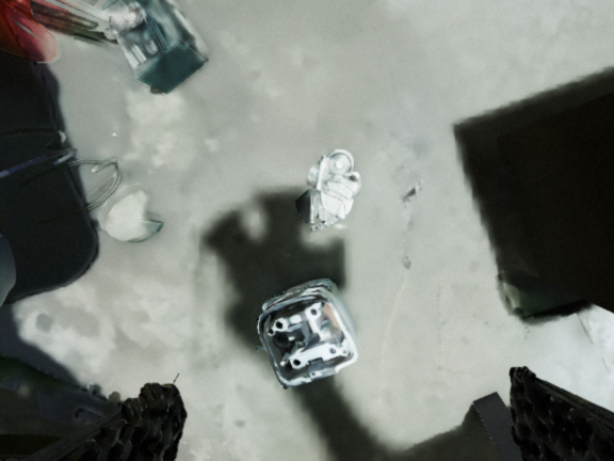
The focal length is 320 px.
[request] Kindly provide the distance between point <142, 404> and the dark teal-grey box located at <149, 41>. No need to be exact. Reply in plain English.
[reply] The Euclidean distance from point <142, 404> to the dark teal-grey box located at <149, 41> measures 48 cm.
[request] Kindly provide the distance between point <85, 128> and point <323, 62>. No need to be exact. Reply in plain English.
[reply] The Euclidean distance from point <85, 128> to point <323, 62> measures 38 cm.
[request] Kindly provide the distance between point <158, 391> and point <156, 170>. No need to be exact. Reply in plain English.
[reply] The Euclidean distance from point <158, 391> to point <156, 170> measures 51 cm.
[request] Kindly provide the distance between point <149, 94> and point <41, 190>. No need to be exact. Reply in plain English.
[reply] The Euclidean distance from point <149, 94> to point <41, 190> measures 24 cm.
[request] Give me the depth of the dark teal-grey box located at <149, 41>. No need to be exact. Reply in plain English.
[reply] Seen from the camera, the dark teal-grey box located at <149, 41> lies at a depth of 44 cm.
[request] Judge whether point <149, 94> lies more than 70 cm away from the camera. (yes/no)
[reply] no
